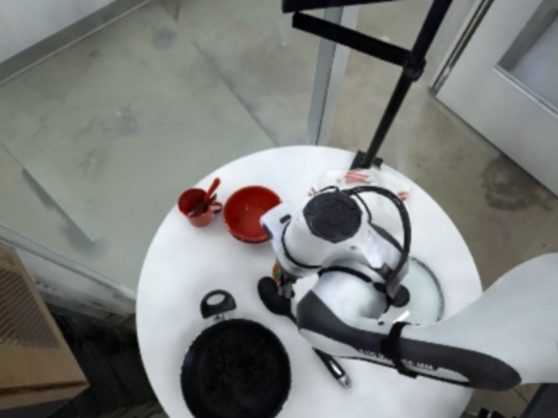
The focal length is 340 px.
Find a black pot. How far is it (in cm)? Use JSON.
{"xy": [227, 413], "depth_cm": 81.6}
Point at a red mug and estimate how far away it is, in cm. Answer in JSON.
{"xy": [186, 202], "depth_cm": 95.1}
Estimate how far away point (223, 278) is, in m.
0.921
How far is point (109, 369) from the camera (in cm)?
100.3
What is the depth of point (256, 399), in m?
0.824
